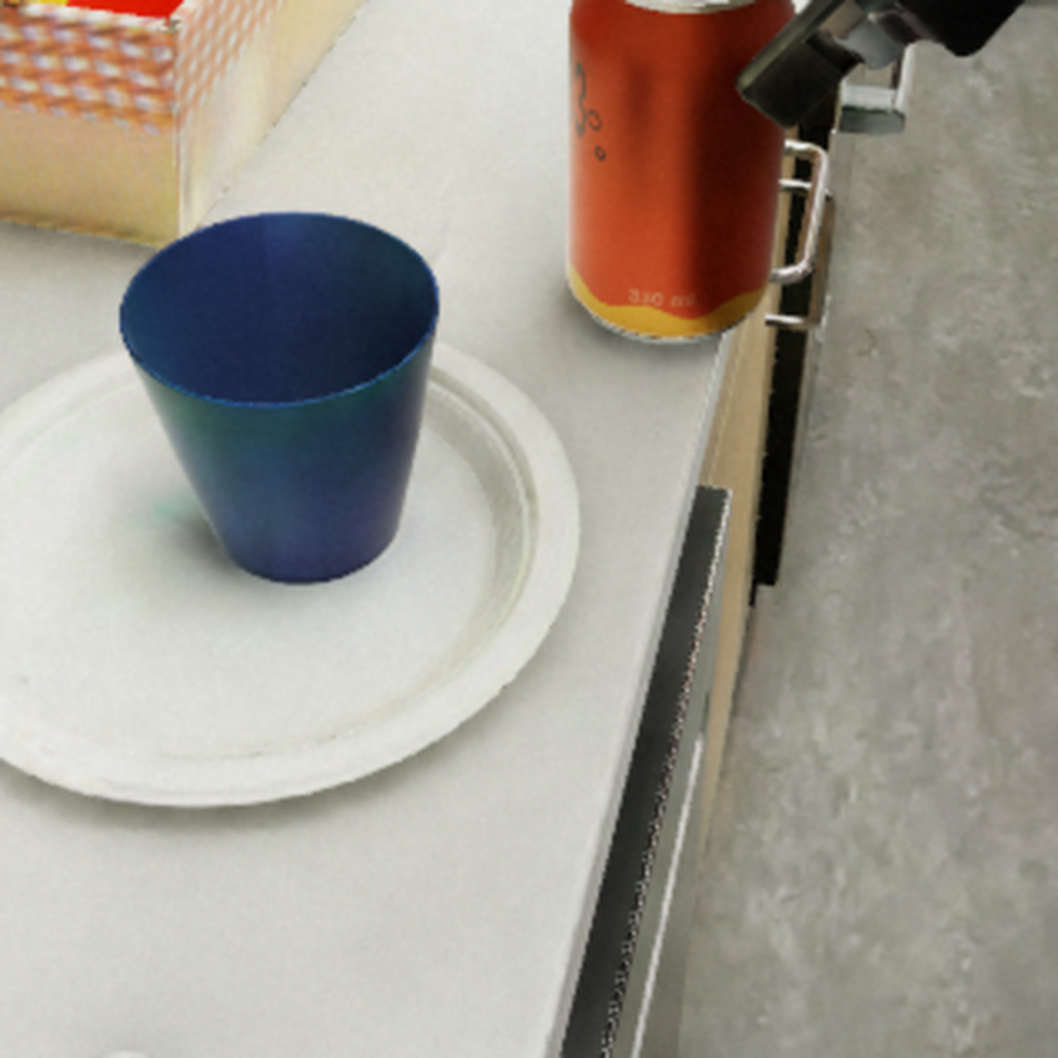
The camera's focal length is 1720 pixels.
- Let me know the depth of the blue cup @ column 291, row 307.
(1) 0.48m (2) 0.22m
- 1
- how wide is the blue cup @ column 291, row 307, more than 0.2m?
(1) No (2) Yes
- 1
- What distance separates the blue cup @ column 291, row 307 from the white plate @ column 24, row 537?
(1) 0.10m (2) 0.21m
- 1
